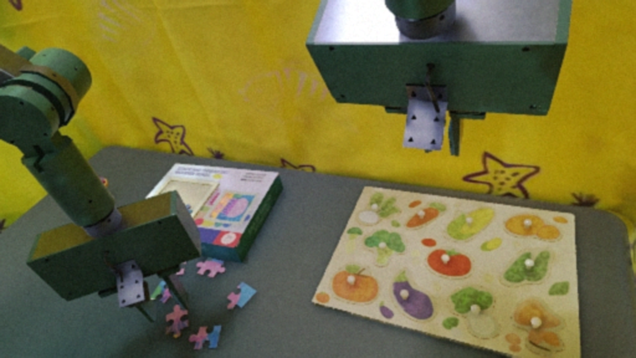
**What's the distance from my viewpoint to the wooden vegetable puzzle board at pixel (490, 249)? Answer in m. Format: JSON**
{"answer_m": 0.532}

**What's the distance from my viewpoint to pixel (49, 60)? Answer in m. Format: JSON**
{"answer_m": 0.371}

**What's the distance from my viewpoint to pixel (560, 1)? Answer in m. Format: JSON**
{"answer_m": 0.222}

